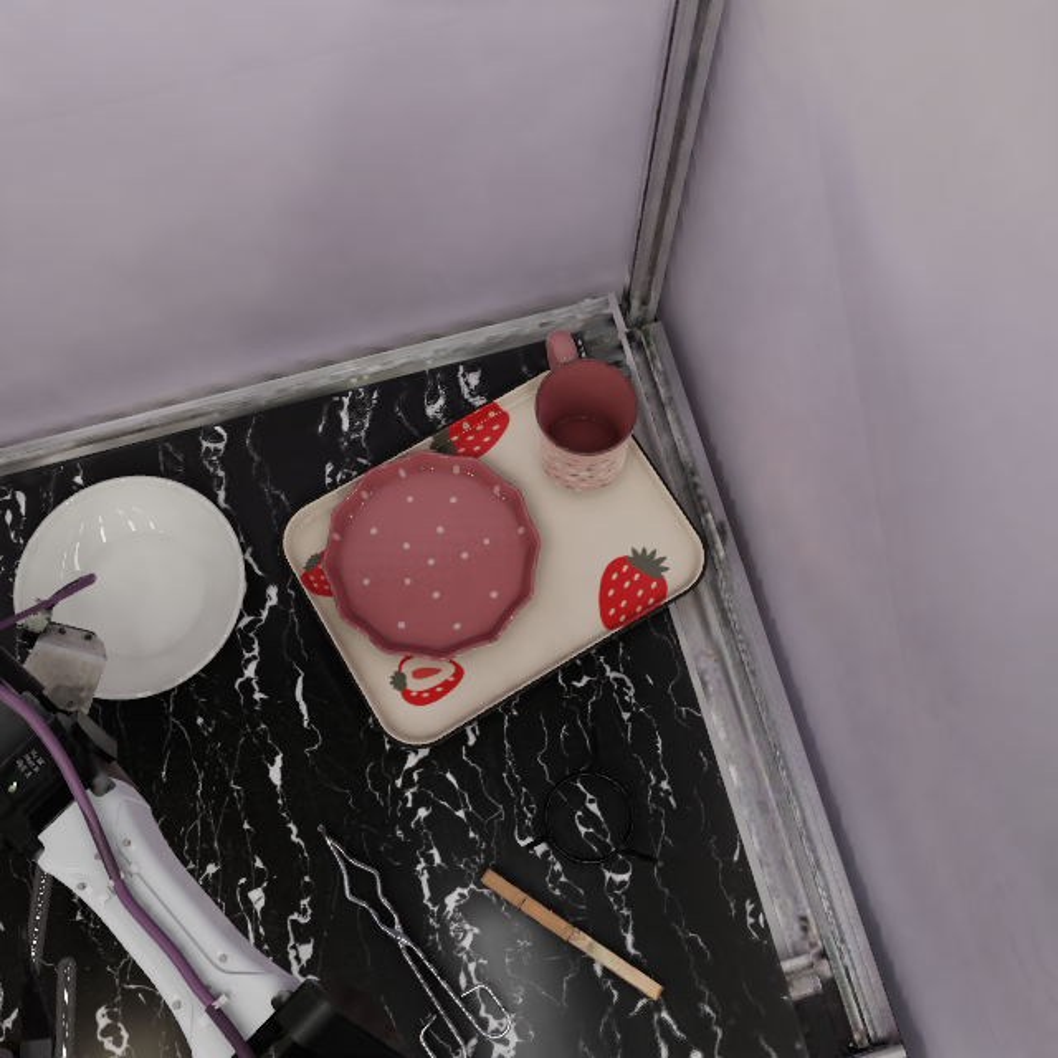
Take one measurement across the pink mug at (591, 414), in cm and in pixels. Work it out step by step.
True span ≈ 9.1 cm
Endpoints: (534, 403), (636, 423)
Span in the image = √((636 − 534)² + (423 − 403)²) = 104 px
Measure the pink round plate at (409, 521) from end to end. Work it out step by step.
True span ≈ 19.6 cm
Endpoints: (327, 539), (535, 571)
Span in the image = √((535 − 327)² + (571 − 539)²) = 210 px
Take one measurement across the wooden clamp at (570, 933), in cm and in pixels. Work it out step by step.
True span ≈ 17.8 cm
Endpoints: (483, 876), (659, 993)
Span in the image = √((659 − 483)² + (993 − 876)²) = 211 px
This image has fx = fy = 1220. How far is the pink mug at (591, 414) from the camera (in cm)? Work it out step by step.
Distance = focal length × true span ÷ span in the image = 1220 × 9.1 ÷ 104 = 106.8 cm
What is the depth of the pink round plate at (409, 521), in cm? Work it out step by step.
Distance = focal length × true span ÷ span in the image = 1220 × 19.6 ÷ 210 = 113.9 cm
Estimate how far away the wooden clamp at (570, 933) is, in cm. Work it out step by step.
Distance = focal length × true span ÷ span in the image = 1220 × 17.8 ÷ 211 = 102.9 cm
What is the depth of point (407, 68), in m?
0.873
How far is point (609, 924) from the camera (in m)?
1.060
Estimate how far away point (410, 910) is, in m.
1.064
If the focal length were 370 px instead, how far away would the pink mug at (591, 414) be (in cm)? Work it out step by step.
Distance = focal length × true span ÷ span in the image = 370 × 9.1 ÷ 104 = 32.4 cm
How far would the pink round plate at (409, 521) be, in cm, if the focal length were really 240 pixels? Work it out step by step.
Distance = focal length × true span ÷ span in the image = 240 × 19.6 ÷ 210 = 22.4 cm
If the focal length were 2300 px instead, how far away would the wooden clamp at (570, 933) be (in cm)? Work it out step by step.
Distance = focal length × true span ÷ span in the image = 2300 × 17.8 ÷ 211 = 194.0 cm
